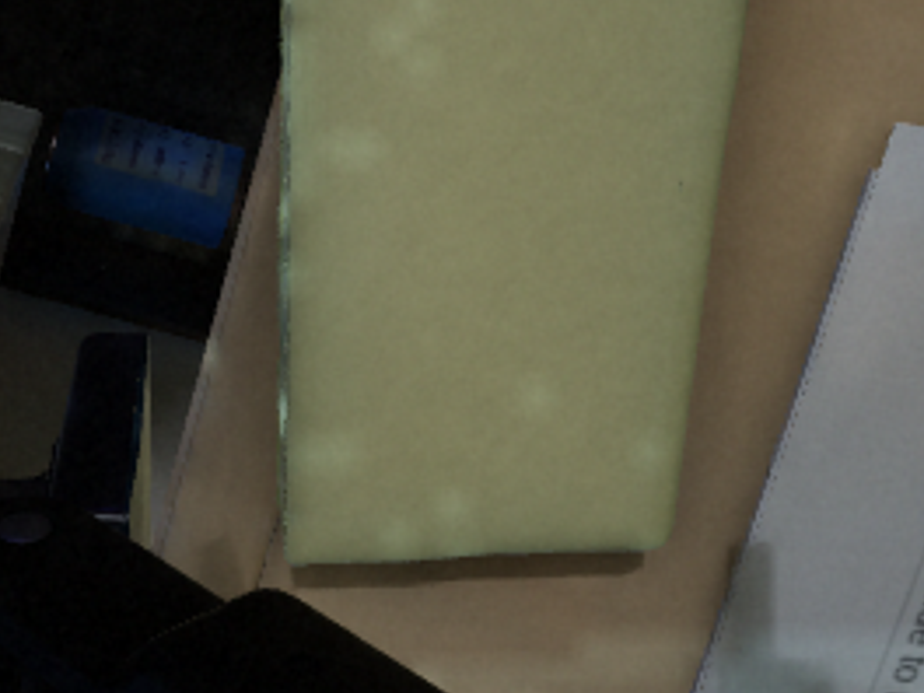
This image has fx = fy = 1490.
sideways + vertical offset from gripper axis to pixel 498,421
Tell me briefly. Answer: It's 0.7 cm to the right and 3.8 cm down.
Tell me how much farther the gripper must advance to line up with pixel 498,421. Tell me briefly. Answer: Something like 6.0 cm.
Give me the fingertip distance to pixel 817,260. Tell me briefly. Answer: Around 10.9 cm, I'd say.
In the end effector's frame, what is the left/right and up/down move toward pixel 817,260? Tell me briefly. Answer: It's 6.4 cm to the right and 2.0 cm down.
